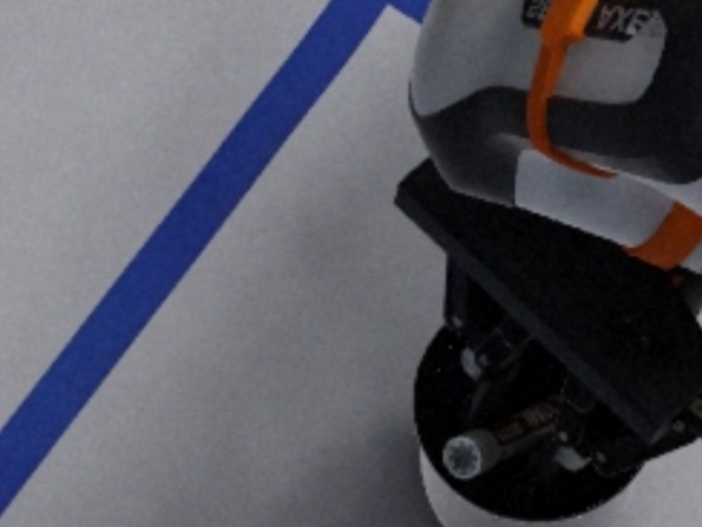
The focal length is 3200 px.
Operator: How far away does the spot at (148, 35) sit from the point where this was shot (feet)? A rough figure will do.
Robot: 5 feet from the camera.
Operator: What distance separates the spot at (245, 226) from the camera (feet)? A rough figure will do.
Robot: Roughly 5 feet from the viewpoint.
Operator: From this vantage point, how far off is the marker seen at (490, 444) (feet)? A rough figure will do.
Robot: It's about 4 feet away.
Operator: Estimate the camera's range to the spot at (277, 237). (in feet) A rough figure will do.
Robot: 5 feet or so.
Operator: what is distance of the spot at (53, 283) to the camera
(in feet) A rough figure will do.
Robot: 5 feet.
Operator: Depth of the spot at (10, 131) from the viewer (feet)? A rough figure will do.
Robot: About 5 feet from the camera.
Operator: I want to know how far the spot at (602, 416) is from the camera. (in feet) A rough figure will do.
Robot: The spot at (602, 416) sits about 4 feet away.
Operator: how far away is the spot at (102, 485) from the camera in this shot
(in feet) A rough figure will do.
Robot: The depth is 5 feet.
